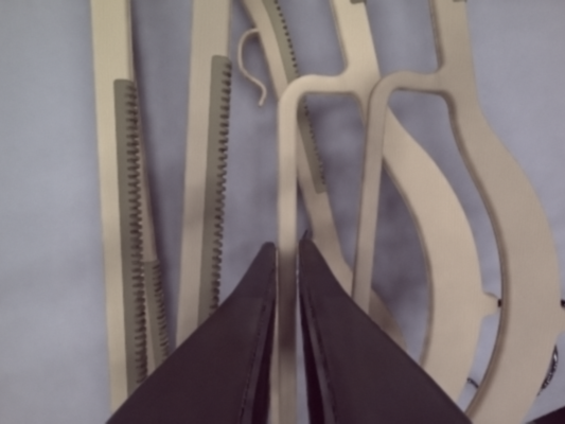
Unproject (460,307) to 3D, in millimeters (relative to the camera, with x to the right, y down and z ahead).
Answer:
(62, 33, 97)

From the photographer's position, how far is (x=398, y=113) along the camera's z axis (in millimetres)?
128

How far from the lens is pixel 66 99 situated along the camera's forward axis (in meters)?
0.12

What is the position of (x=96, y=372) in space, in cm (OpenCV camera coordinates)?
(-8.4, 7.3, 13.2)

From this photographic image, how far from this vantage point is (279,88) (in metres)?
0.12

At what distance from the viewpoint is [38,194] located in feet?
0.39

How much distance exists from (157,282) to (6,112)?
0.288ft

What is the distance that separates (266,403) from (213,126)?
0.08 metres

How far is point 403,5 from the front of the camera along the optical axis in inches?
4.78

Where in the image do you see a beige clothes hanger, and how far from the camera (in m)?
(118,222), 0.093 m

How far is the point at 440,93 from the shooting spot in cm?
9.1

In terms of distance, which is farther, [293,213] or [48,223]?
[48,223]

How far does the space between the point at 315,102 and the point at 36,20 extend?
0.364 ft

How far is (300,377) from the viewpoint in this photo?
0.465 ft

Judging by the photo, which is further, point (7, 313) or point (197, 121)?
point (7, 313)

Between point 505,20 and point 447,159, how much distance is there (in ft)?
0.22

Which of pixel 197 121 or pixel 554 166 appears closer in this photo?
pixel 197 121

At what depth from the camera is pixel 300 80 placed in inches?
3.62
